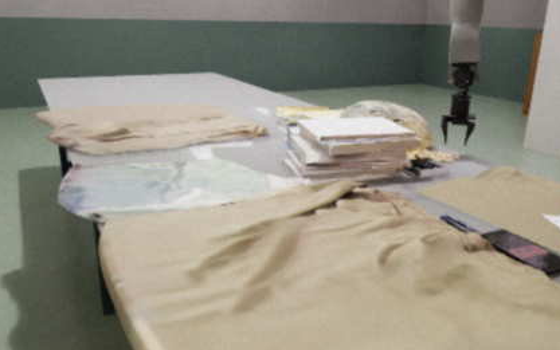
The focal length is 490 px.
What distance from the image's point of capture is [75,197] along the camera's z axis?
114.5 cm

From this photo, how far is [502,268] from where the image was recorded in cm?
84.2

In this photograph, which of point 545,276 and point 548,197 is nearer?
point 545,276

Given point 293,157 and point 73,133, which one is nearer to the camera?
point 293,157

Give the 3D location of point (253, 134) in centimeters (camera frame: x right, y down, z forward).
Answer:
(-9.6, -14.5, 174.3)

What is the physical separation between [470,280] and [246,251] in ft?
1.247

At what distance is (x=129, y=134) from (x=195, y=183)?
1.626 ft

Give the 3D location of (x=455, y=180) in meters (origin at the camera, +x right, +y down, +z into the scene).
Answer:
(0.481, 0.015, 1.311)

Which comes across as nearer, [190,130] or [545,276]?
[545,276]

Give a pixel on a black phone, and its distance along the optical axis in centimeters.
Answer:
(509, 246), 94.2 centimeters

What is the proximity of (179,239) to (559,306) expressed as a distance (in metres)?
0.639

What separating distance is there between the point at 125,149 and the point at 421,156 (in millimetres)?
943

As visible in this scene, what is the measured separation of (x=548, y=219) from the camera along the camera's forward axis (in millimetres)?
1076

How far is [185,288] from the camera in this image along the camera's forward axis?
0.760 m

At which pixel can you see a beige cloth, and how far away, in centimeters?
(513,207), 114.2 centimeters

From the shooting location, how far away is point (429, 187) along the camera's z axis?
1275 millimetres

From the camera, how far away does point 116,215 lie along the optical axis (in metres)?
1.066

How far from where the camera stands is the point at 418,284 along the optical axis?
787 mm

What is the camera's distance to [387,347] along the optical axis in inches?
24.57
